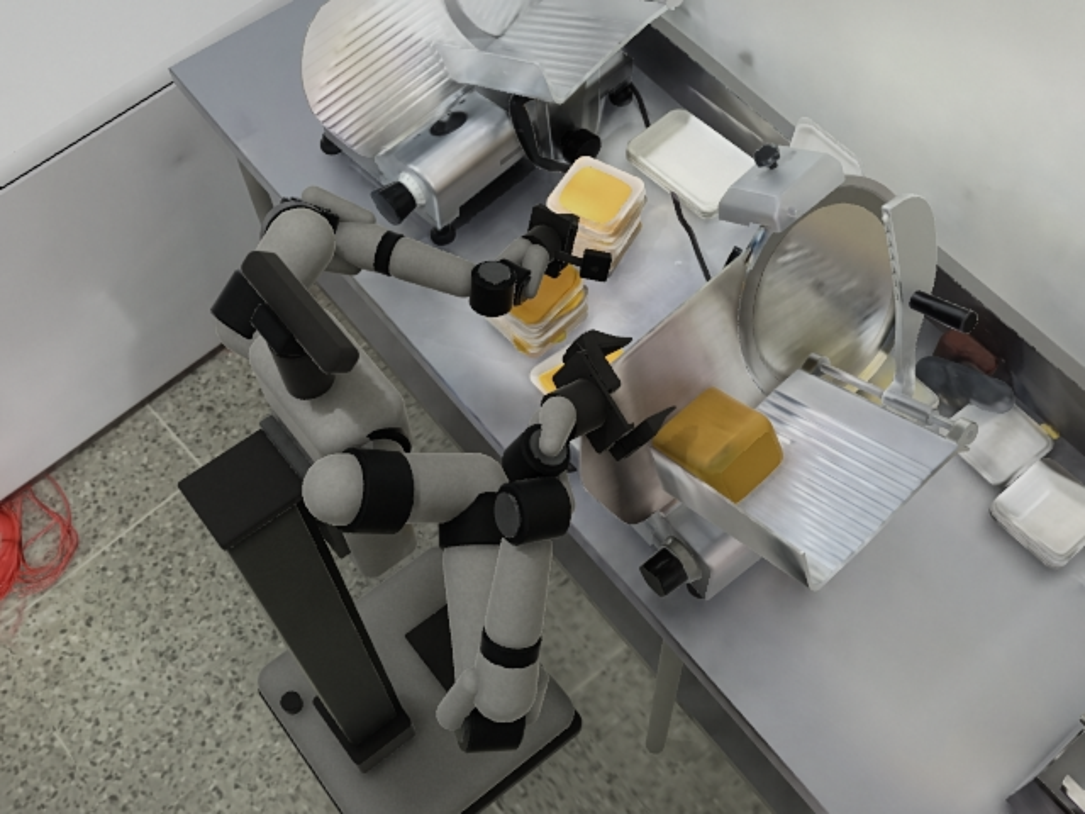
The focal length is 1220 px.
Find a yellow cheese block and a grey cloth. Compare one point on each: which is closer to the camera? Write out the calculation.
Yellow cheese block: pixel (707, 431), depth ≈ 153.2 cm
Grey cloth: pixel (972, 384), depth ≈ 182.9 cm
Compare the depths: 153.2 < 182.9
Closer: yellow cheese block
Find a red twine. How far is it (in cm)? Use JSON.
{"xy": [14, 523], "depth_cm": 276.3}
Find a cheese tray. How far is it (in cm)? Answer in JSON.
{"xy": [589, 199], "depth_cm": 194.8}
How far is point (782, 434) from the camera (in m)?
1.59
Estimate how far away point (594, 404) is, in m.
1.29
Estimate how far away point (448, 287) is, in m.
1.72
